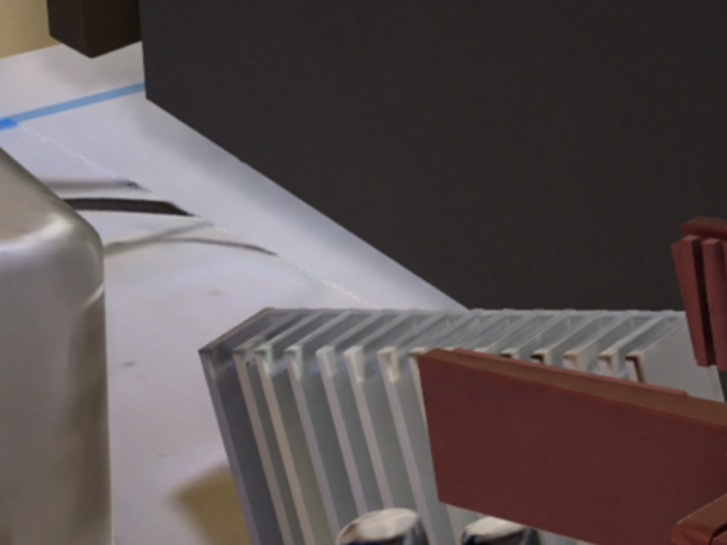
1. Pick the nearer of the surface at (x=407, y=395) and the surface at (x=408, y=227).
surface at (x=407, y=395)
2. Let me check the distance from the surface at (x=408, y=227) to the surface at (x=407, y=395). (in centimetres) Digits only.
15.7
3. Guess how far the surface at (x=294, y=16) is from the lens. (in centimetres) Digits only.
82.9
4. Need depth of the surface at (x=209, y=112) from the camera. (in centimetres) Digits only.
87.4
